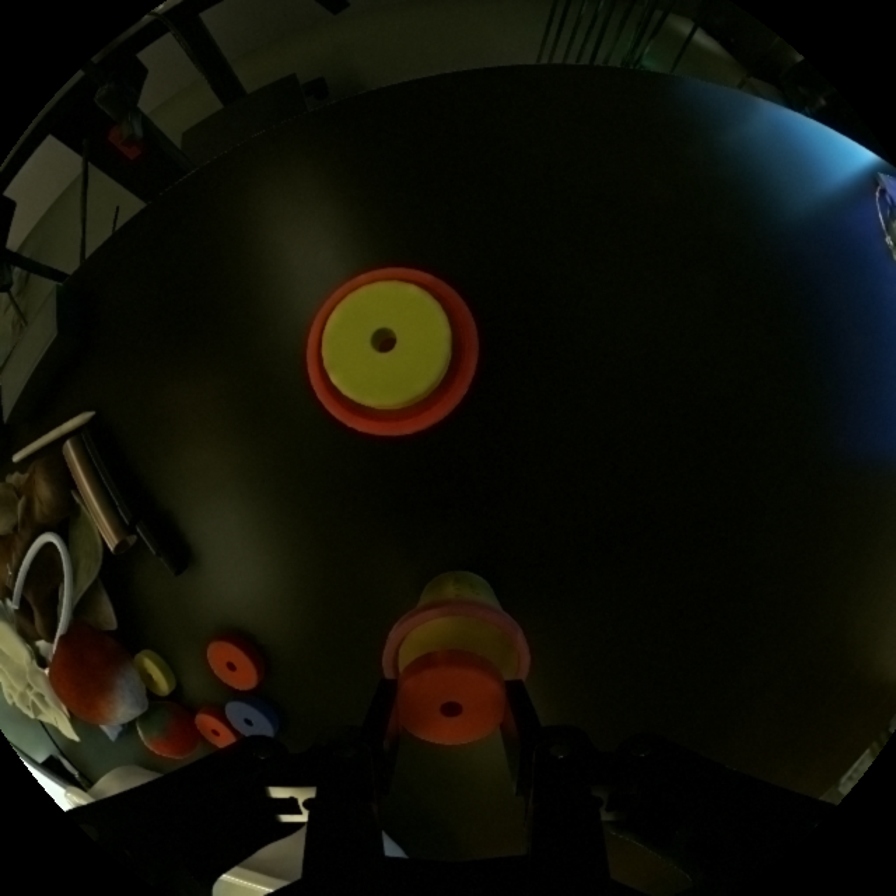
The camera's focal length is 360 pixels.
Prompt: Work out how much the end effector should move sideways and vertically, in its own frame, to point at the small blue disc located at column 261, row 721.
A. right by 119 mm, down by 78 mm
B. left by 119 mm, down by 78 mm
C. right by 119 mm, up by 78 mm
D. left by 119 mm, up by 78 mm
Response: B

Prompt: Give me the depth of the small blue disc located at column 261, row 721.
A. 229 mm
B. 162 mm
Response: B

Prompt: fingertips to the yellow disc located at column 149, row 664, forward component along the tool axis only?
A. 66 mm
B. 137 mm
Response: A

